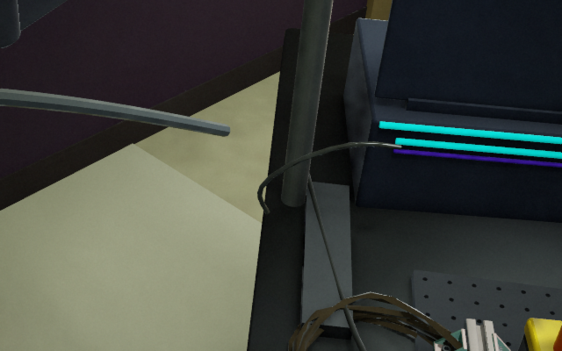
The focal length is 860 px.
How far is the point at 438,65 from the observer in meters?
0.913

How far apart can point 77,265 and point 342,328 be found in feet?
4.384

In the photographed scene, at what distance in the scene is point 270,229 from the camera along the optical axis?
939 millimetres

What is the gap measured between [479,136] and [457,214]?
11.1 cm

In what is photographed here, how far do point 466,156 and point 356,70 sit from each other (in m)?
0.207

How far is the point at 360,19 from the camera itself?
1113mm

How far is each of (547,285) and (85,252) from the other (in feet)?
4.545

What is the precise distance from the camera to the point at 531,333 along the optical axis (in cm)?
69.2

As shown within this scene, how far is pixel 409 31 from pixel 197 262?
129.0 centimetres

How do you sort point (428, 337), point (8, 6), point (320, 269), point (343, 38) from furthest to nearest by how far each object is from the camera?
1. point (343, 38)
2. point (320, 269)
3. point (428, 337)
4. point (8, 6)

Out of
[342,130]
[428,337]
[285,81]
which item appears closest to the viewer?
[428,337]

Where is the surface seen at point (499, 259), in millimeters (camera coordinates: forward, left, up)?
(937, -237, -91)

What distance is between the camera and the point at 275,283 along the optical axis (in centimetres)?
87.1

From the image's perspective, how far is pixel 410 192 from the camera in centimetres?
97.5

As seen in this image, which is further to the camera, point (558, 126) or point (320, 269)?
point (558, 126)

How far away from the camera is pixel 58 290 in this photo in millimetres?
1962

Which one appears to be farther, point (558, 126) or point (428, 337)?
point (558, 126)

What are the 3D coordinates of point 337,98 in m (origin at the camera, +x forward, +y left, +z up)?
(1.177, -0.077, 0.105)

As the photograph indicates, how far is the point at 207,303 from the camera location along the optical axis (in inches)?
77.79

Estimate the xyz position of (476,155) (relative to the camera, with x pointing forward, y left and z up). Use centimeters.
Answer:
(94.5, -21.4, 2.2)

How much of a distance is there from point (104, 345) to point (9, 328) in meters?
0.211

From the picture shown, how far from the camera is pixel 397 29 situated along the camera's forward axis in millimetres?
888

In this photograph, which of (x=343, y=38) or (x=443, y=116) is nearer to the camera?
(x=443, y=116)
